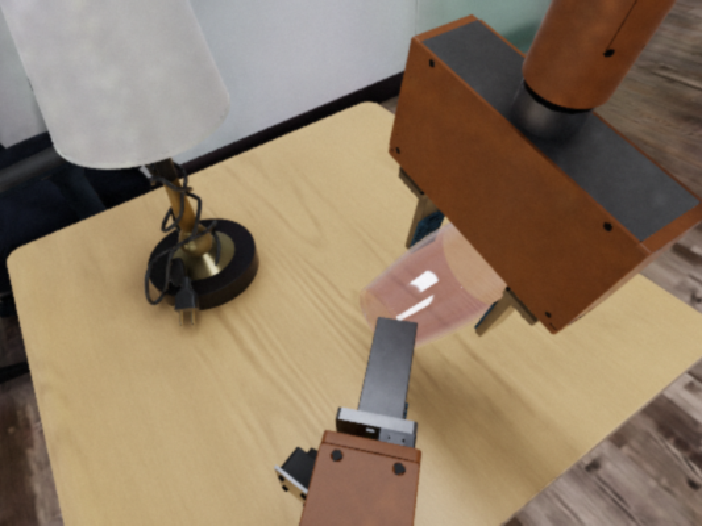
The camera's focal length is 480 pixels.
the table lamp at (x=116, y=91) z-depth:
34.6 cm.
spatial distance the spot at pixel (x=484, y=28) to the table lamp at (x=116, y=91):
25.6 cm.
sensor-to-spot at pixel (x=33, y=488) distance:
114.2 cm.
